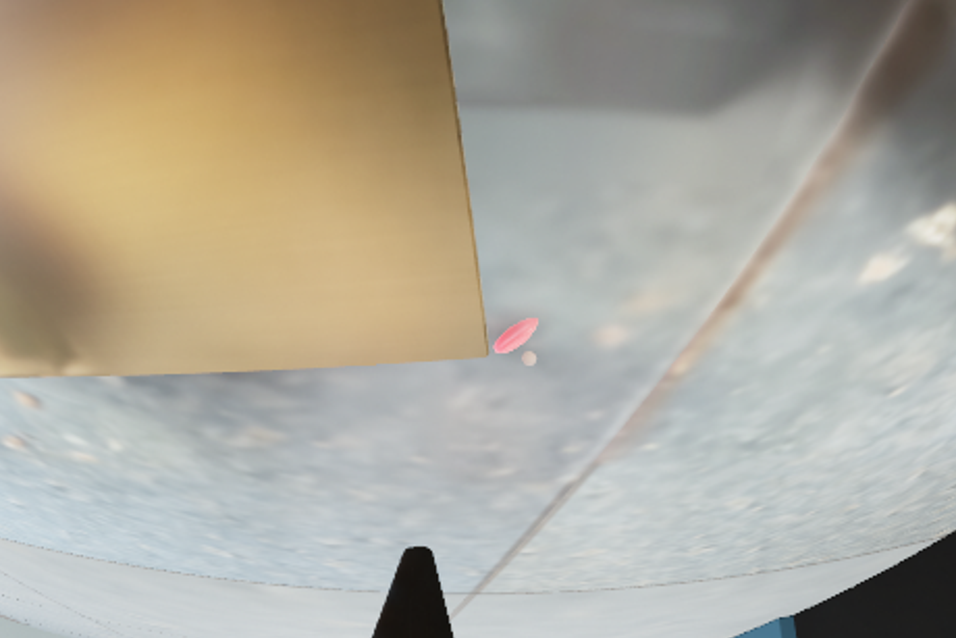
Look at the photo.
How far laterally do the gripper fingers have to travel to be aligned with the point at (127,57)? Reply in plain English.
Roughly 3.2 centimetres to the left.
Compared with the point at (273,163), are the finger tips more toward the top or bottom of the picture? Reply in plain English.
The finger tips are nearer the bottom of the picture than the point at (273,163).
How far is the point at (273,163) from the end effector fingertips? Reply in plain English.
I estimate 8.0 centimetres.
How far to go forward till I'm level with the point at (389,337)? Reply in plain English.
Still 1.9 centimetres.
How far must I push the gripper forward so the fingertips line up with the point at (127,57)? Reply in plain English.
I'd say 0.5 centimetres.
